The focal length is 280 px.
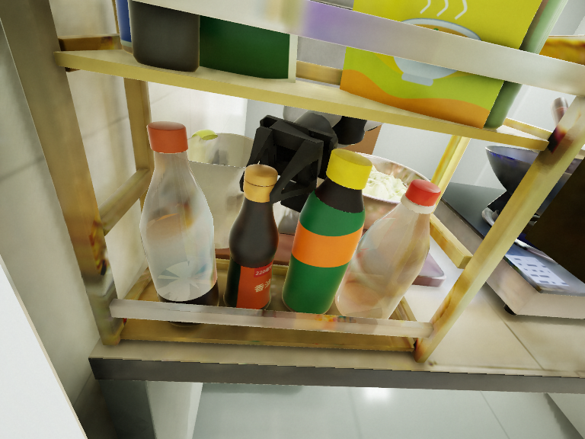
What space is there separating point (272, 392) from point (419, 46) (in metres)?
1.17

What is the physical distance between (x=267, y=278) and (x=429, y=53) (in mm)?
282

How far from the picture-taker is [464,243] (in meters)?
0.58

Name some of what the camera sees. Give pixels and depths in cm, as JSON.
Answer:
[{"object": "dark sauce bottle", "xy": [259, 235], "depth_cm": 31.3}, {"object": "green bottle", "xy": [331, 206], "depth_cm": 29.8}, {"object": "wooden spice rack", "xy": [66, 161], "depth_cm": 20.2}]

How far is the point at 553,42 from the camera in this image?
0.24 meters

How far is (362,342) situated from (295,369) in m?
0.10

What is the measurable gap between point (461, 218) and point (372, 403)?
875mm

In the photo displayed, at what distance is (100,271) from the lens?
265mm

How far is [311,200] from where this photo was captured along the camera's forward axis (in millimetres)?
313

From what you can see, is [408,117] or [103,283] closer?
[408,117]

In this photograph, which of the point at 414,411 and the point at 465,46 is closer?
the point at 465,46

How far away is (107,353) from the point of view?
0.32 metres

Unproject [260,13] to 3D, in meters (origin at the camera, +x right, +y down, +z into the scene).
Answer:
(-0.019, -0.124, 0.167)

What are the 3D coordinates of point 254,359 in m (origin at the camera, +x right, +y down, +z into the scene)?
(-0.046, 0.171, 0.339)

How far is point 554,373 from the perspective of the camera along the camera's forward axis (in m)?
0.40

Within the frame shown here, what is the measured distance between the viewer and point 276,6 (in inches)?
6.53

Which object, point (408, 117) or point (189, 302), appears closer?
point (408, 117)

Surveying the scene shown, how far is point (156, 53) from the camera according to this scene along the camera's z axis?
190 mm
